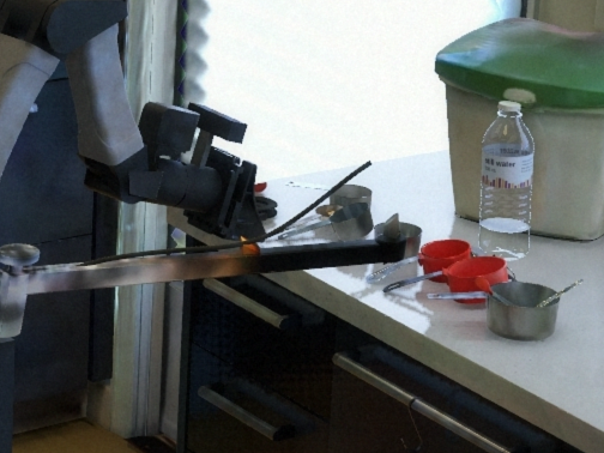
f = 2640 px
If I'm looking through this camera, how far away is the drawer located at x=259, y=438, in m?
3.45 m.

What's the range from the camera to the surface at x=465, y=207, in m?
3.48 m.

Which is the more distant of the surface at x=17, y=350 and the water bottle located at x=497, y=167?
The surface at x=17, y=350.

How far does the camera sit from the surface at x=591, y=145, in m?
3.36 m.

How far away from the viewer does the surface at x=272, y=228 sit, in m?
3.41 m.

